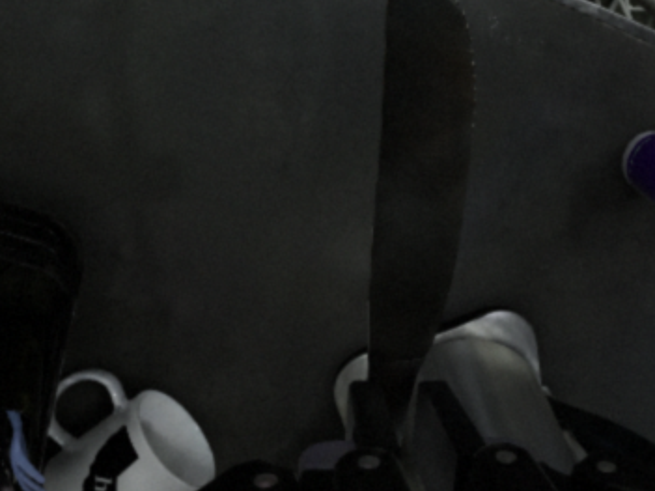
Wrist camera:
[request] Could you figure out which of the point at [0, 473] and the table knife at [437, 92] is farther away?
[reply] I think the point at [0, 473].
[request] How much distance separates the camera from the point at [454, 372]?
[reply] It's roughly 49 cm from the lens.
[request] Nearer to camera: the point at [0, 413], or the point at [127, 264]?
[reply] the point at [0, 413]
[request] Measure how far the point at [127, 264] and the table knife at [437, 92] are from each other.
[reply] ~40 cm
[request] From this vantage point, how far off is the point at [275, 284]?
[reply] It's about 50 cm away.
